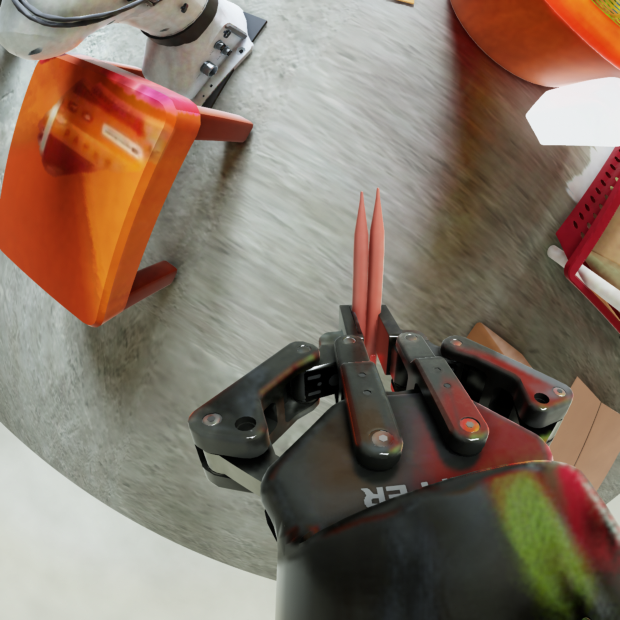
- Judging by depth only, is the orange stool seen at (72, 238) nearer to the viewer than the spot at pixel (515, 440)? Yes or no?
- No
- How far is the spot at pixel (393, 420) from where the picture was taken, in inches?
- About 3.1 inches.
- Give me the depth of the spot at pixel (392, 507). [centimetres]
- 4.0 centimetres or so.
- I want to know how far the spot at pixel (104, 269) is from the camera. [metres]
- 0.343 metres.
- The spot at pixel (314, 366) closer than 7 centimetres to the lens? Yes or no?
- No
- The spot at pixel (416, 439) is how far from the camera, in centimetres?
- Somewhere near 8.0 centimetres.
